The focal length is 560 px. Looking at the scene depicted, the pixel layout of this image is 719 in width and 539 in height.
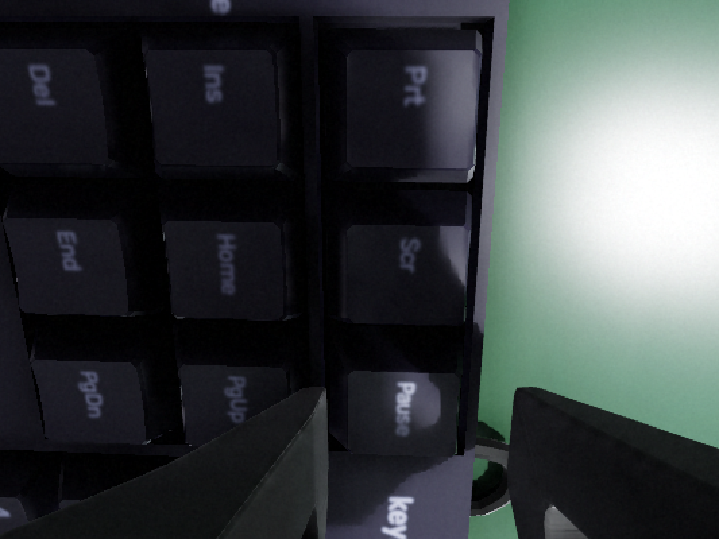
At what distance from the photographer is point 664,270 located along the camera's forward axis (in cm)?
9.2

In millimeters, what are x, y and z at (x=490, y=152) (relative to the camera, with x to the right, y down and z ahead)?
(16, -14, 67)

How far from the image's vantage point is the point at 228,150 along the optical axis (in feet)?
0.211

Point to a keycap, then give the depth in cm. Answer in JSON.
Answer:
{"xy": [399, 417], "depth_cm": 7.3}

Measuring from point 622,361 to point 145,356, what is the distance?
3.07 inches

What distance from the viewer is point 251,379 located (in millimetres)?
73

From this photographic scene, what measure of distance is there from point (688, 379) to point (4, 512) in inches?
4.43

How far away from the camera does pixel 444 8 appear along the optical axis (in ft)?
0.206

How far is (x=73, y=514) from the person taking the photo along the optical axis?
28 millimetres

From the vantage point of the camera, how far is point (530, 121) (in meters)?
0.085

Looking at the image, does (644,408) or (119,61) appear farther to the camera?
(644,408)

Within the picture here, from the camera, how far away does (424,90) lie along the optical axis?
0.200 feet

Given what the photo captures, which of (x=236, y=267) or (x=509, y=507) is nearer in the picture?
(x=236, y=267)

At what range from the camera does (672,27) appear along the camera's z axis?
0.266ft

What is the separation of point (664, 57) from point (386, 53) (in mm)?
49

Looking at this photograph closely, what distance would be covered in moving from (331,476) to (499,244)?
45 millimetres

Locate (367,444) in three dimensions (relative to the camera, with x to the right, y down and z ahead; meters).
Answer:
(0.001, 0.023, 0.075)

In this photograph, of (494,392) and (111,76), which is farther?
(494,392)
